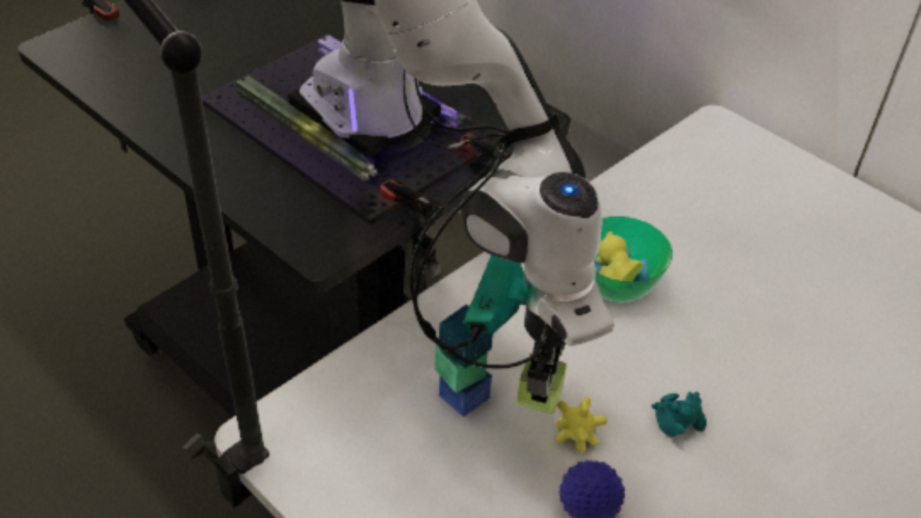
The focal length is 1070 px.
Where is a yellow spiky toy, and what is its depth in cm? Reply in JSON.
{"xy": [579, 425], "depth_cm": 148.8}
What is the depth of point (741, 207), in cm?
188.4
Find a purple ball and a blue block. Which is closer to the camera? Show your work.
Purple ball: pixel (589, 496), depth ≈ 137.4 cm
Blue block: pixel (463, 401), depth ≈ 153.0 cm
Depths: 137.4 < 153.0
Closer to the camera: purple ball
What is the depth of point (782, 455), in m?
1.510
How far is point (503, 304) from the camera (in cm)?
135.1
